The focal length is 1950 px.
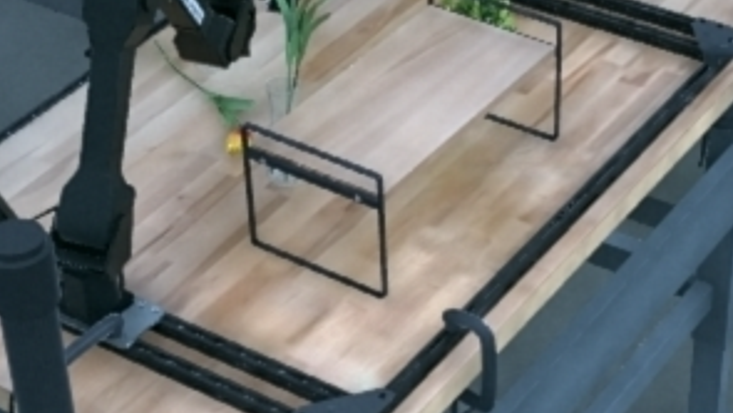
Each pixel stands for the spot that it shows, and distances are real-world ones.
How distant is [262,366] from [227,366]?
0.053 metres

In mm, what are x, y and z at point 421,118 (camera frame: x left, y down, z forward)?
(-66, -106, 2348)

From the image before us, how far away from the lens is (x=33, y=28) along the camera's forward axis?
4392mm

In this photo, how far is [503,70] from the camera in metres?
2.426

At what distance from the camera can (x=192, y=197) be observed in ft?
8.147

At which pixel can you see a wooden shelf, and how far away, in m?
[418,85], 2.406 m

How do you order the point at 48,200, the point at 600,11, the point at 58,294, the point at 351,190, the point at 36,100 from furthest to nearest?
the point at 36,100, the point at 600,11, the point at 48,200, the point at 351,190, the point at 58,294

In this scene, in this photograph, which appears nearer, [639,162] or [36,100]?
[639,162]

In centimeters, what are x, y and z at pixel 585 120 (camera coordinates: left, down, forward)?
(-29.1, -11.4, 259.1)

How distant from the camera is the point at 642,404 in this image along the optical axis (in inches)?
131.05

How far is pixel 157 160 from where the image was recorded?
8.373 feet

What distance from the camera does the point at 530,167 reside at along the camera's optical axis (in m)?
2.509

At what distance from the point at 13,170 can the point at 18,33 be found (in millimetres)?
1890

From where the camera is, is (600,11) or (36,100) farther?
(36,100)

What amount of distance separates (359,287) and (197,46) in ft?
1.162

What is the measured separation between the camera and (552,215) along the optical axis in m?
2.427

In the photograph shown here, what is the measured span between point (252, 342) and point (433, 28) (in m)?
0.513

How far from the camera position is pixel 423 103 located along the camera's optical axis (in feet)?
7.789
